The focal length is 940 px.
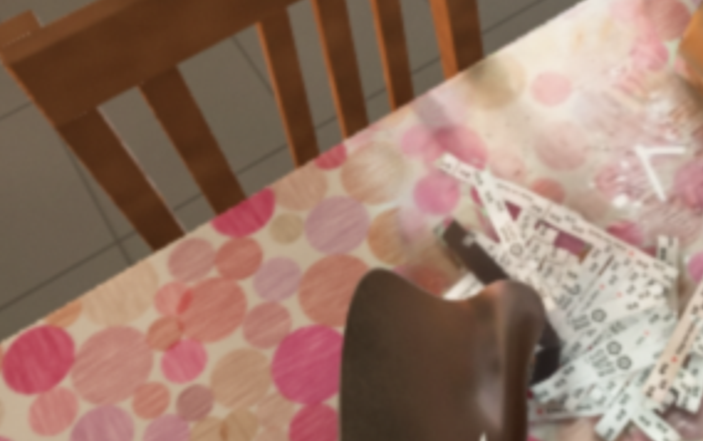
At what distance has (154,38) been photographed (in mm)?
813

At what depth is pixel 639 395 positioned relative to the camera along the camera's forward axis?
82.7 centimetres

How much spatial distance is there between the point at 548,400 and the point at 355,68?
39.8 cm

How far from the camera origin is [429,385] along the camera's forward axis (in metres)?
0.66

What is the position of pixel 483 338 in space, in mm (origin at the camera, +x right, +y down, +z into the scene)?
(98, 87, 700)

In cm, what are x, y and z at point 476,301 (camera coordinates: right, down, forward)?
(9.6, 6.2, 72.4)

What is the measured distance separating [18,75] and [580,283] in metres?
0.51

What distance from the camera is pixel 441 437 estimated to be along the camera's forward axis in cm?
63.6

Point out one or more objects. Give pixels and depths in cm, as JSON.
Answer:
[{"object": "dark brown bag", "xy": [434, 390], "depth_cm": 65.4}]

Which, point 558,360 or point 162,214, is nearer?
point 558,360

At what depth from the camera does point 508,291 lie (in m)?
0.74

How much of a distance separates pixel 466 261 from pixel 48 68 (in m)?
0.40

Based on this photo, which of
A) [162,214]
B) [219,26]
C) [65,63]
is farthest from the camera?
[162,214]

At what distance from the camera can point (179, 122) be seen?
921mm

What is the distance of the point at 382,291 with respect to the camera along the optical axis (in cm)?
69.0

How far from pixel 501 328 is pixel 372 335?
11.0 cm

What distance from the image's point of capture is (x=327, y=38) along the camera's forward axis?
3.066ft
